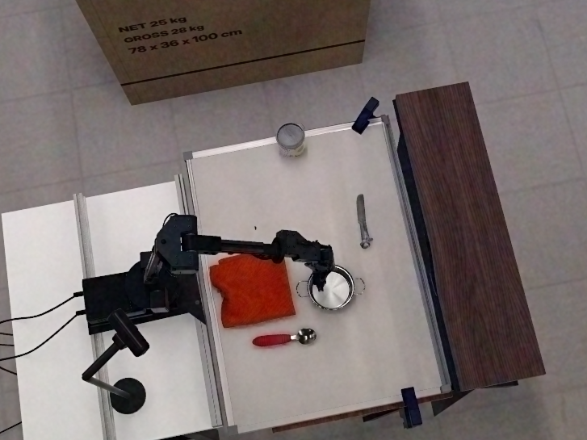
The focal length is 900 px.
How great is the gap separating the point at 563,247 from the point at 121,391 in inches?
57.71

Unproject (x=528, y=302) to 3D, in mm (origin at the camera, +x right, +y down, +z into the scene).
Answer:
(695, 244, 2655)

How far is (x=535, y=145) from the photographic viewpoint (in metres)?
2.792

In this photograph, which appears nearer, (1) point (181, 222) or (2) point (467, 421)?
(1) point (181, 222)

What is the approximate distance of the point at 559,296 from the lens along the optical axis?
8.712ft

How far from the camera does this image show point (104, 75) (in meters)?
2.921

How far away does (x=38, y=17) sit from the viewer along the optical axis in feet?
9.811

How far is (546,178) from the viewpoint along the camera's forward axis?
276.0cm

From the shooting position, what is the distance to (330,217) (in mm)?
1988

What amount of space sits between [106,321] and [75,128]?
1120 mm

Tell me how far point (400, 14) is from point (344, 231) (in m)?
1.209

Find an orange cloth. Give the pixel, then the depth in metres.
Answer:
(266, 298), 1.935 metres

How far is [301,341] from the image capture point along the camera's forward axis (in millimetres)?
1909

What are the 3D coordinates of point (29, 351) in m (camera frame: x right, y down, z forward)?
(-0.562, 0.280, 1.943)

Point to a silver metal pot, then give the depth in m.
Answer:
(335,297), 1.936 m

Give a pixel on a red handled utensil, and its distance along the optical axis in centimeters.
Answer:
(307,336), 191.5 centimeters

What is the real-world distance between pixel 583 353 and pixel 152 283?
4.560 ft

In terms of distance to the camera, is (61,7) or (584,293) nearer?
(584,293)

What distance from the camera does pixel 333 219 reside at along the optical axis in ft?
6.520

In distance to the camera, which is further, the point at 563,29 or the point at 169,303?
the point at 563,29
